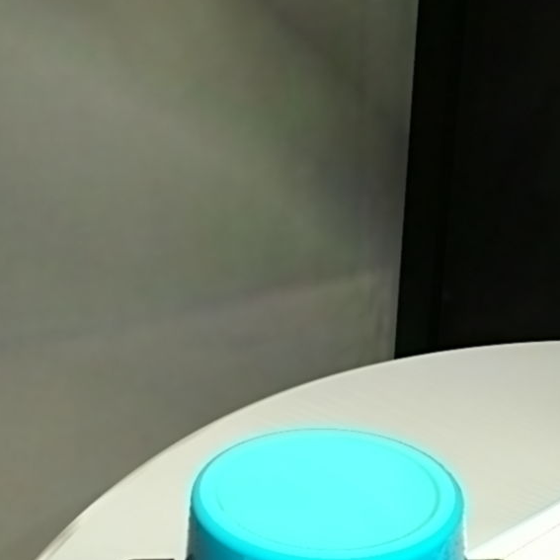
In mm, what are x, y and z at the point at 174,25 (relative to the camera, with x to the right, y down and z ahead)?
(-108, -259, 818)

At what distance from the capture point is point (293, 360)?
106.4 cm

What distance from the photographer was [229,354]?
96.9cm

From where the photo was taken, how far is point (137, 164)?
32.10 inches

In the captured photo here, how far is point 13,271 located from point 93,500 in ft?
0.915

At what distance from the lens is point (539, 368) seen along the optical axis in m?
0.629

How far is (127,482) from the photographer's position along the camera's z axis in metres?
0.439

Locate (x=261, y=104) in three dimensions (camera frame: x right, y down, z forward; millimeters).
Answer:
(-22, -203, 930)

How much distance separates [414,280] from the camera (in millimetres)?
1361

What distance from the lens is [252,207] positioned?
3.119ft

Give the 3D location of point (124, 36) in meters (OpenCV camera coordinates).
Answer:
(-0.150, -0.236, 0.777)

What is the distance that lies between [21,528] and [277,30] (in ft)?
2.011

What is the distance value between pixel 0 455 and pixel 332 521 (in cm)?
74.2

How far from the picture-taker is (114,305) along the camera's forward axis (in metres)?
0.826

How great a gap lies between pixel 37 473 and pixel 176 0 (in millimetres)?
499

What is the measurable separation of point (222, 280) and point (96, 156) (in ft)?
0.754

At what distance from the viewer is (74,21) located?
73.4cm
